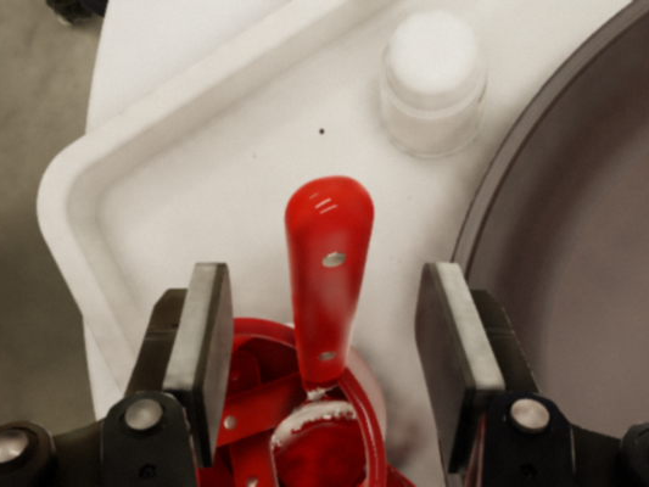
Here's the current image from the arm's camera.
Looking at this photo, is the small white container located at (440, 71) farther from the camera than the red handled utensil located at (307, 436)? Answer yes or no. no
Less than 580 millimetres from the camera: is that where point (12, 115) is? Answer yes or no. no
Which has the lower depth value, point (613, 98) or point (139, 444)? point (139, 444)
Given point (231, 248) and point (473, 458), return the one closer to the camera. point (473, 458)
